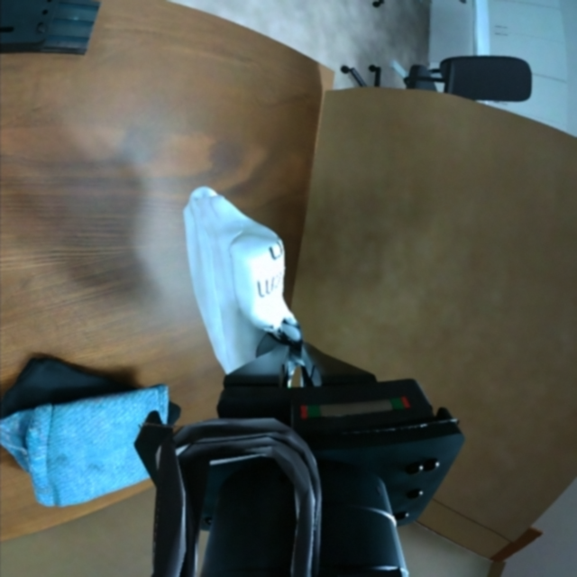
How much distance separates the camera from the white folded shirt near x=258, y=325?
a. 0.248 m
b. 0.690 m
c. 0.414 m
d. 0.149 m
d.

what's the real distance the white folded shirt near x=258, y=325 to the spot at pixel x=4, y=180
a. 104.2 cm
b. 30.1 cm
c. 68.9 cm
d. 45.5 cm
b.

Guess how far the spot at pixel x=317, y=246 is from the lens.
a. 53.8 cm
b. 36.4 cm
a.

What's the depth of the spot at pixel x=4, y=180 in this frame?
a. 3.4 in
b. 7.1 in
b.

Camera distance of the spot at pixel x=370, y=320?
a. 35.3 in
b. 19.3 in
b.

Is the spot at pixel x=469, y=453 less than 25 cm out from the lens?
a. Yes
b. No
b.

